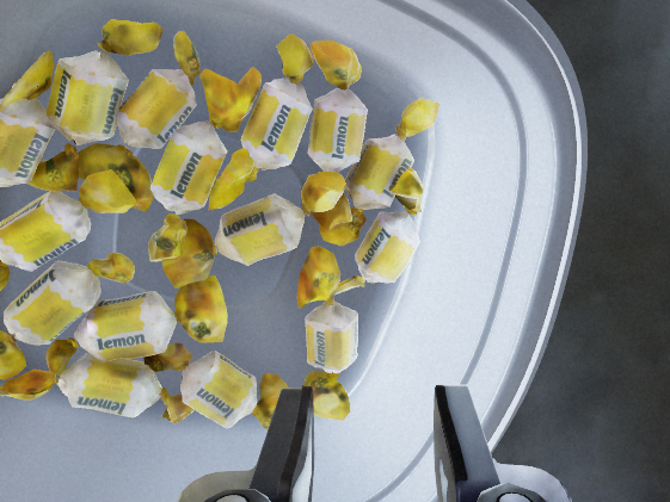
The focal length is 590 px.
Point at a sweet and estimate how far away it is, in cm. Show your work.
Location: (326, 329)
Opposite edges: (325, 249), (332, 419)
Size in pixels = √((332 - 325)² + (419 - 249)²) = 170 px
True size ≈ 5.8 cm
Distance from the camera = focal length × true size / size in pixels = 590 × 5.8 / 170 = 20.1 cm
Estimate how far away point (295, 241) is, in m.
0.17
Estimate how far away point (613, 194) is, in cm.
22.0
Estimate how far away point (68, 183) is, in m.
0.16
